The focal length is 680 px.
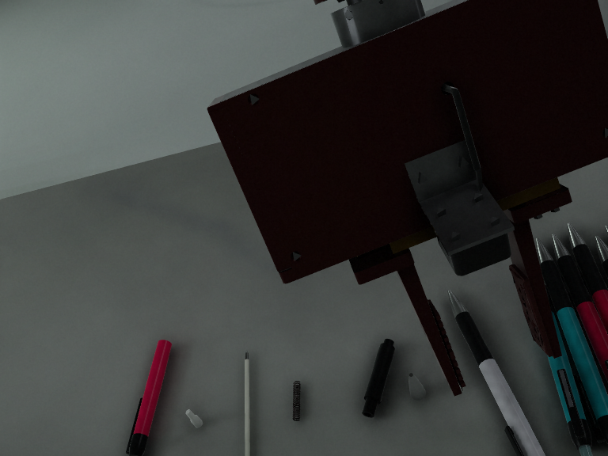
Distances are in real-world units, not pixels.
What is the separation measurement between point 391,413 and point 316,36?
6.024 ft

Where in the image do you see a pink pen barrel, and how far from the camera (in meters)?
(142, 410), 0.425 meters

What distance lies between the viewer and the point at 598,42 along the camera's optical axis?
277 mm

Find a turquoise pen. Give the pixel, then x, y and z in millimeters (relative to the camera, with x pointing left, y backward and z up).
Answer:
(581,362), at (-146, -360, -71)

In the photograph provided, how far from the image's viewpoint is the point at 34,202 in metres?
0.630

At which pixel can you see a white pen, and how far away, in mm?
(515, 434), 348 mm

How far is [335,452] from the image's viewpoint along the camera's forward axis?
379mm

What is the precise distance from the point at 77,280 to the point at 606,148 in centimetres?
40.3

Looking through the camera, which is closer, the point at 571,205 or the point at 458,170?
the point at 458,170

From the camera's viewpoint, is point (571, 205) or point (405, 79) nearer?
point (405, 79)

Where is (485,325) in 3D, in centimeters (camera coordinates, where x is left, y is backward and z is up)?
(-10.7, -40.3, -5.8)

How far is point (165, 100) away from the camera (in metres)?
2.105

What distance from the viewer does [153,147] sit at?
6.416ft

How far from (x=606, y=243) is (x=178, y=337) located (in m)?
0.283

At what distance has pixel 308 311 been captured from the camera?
1.477 feet

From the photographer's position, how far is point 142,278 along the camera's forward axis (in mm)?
519

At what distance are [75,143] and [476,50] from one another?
1.986 meters

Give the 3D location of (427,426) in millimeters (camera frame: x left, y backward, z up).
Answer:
(-68, -373, -108)

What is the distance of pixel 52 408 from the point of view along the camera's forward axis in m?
0.462

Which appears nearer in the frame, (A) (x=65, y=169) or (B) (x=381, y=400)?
(B) (x=381, y=400)
